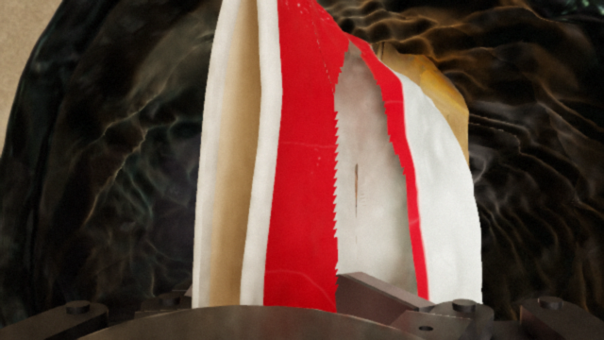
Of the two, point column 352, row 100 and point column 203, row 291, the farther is point column 352, row 100.
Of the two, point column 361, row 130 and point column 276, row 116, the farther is point column 361, row 130.
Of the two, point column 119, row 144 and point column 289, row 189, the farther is point column 119, row 144.
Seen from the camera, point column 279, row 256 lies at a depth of 137 millimeters.
